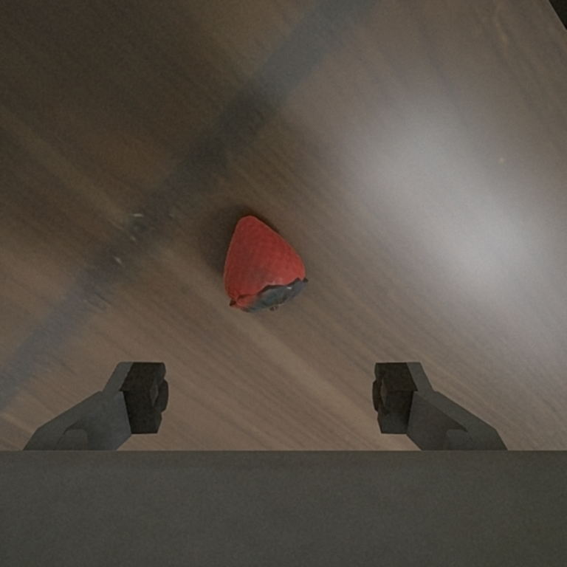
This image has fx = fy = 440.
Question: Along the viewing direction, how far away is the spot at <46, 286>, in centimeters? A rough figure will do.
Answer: I'd estimate 26 cm.

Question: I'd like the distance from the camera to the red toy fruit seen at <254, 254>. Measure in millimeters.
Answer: I'd say 212 mm.

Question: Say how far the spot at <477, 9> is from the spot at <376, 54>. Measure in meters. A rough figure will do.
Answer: roughly 0.05 m

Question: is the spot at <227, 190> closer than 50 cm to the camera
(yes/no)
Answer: Yes

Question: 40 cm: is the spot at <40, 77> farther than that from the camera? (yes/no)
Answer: No

